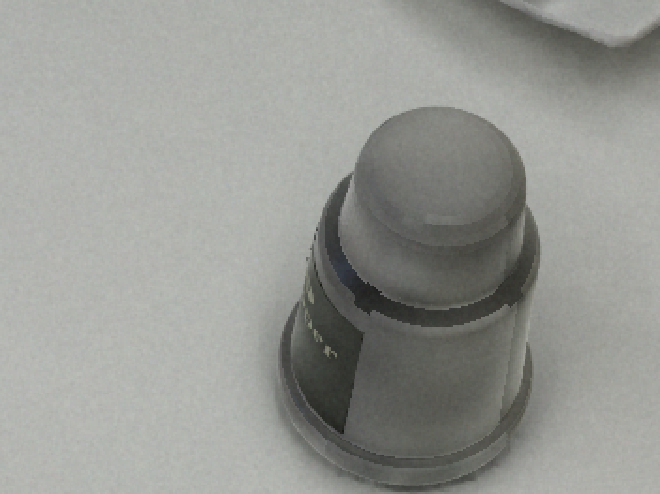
Euclidean the small grey shaker near (397, 367)–point (299, 414): 3 centimetres
camera range to point (149, 282): 78 centimetres
depth reading for the small grey shaker near (397, 367): 73 centimetres
camera-to-point (454, 432) distance: 75 centimetres
